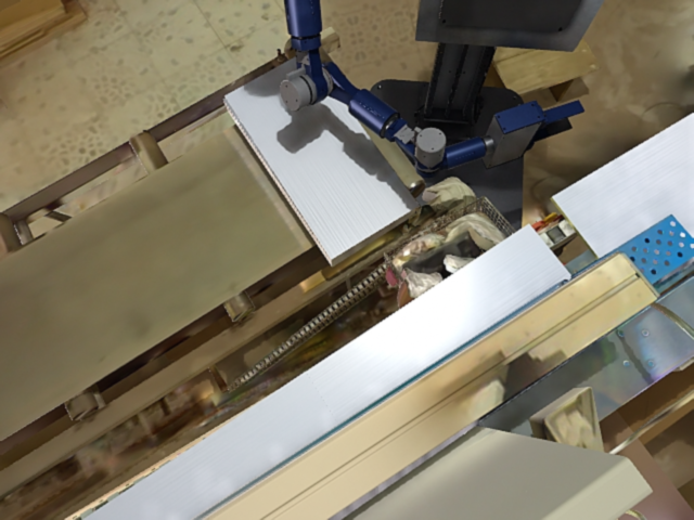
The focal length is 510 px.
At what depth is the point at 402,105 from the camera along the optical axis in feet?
5.520

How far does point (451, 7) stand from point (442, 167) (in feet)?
0.950

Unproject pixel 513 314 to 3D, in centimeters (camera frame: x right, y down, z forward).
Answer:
(28.0, 9.2, 85.5)

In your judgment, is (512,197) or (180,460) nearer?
(180,460)

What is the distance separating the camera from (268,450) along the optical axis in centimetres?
86.9

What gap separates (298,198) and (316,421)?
51.6 centimetres

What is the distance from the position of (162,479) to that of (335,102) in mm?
891

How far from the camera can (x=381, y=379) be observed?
35.18 inches

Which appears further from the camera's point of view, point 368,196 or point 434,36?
point 368,196

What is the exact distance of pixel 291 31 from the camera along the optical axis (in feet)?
3.104

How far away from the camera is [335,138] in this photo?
47.62 inches

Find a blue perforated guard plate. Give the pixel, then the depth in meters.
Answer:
(676, 261), 0.883 meters

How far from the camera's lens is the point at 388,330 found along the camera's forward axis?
916mm

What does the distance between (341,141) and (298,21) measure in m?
0.330

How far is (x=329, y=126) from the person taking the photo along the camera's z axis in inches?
47.99

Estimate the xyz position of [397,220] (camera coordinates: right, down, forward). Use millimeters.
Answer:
(117, -92, 1176)

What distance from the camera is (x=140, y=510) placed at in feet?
2.790

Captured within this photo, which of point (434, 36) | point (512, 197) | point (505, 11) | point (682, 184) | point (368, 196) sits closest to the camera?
point (505, 11)
